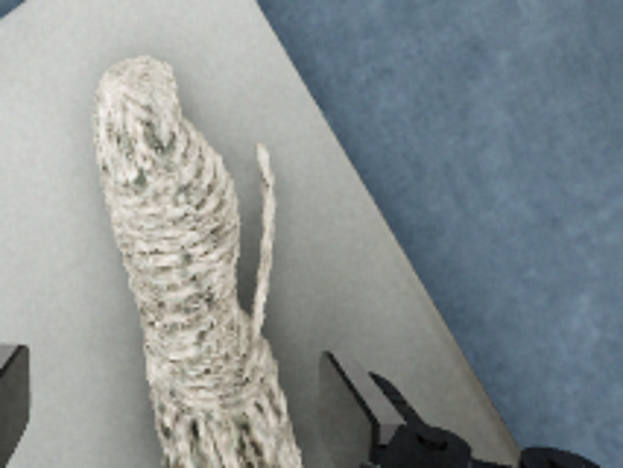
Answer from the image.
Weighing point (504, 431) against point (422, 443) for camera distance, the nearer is point (422, 443).
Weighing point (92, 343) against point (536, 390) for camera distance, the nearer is point (92, 343).
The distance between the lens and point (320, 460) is 0.248m.
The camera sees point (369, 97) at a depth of 0.236m.
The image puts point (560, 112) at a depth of 0.256m.
